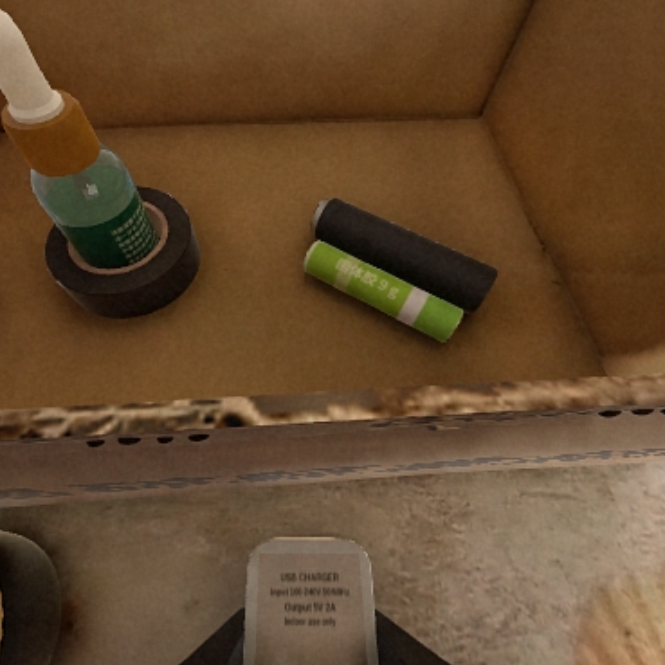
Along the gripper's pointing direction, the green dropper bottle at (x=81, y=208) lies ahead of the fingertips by 2.7 cm.
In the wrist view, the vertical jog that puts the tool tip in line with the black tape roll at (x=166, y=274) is 9.6 cm up.
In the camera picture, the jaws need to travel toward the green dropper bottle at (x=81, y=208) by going up.
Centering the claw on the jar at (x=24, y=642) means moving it 7.1 cm to the left and 0.6 cm down.
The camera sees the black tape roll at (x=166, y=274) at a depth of 14.5 cm.
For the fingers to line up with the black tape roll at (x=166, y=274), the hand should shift 5.3 cm to the left.
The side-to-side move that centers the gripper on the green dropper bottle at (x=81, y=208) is 7.2 cm to the left.
